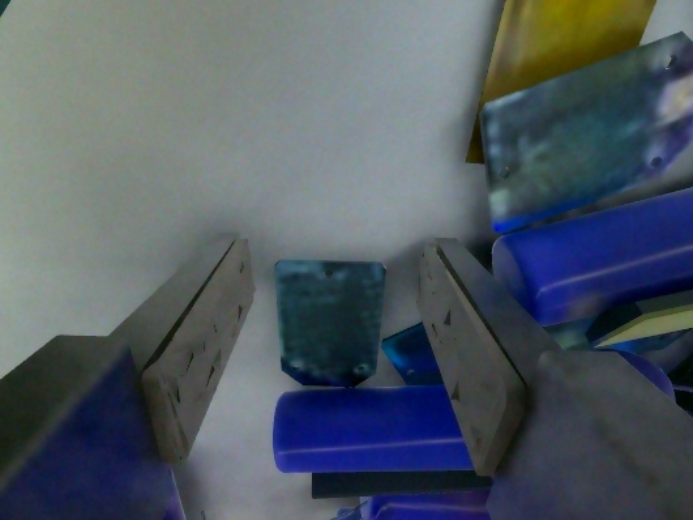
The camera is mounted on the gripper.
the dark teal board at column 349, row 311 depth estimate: 8.0 cm
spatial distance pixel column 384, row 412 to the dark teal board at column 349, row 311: 2.4 cm
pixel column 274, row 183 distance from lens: 7.0 cm
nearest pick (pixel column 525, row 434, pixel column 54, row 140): pixel column 525, row 434
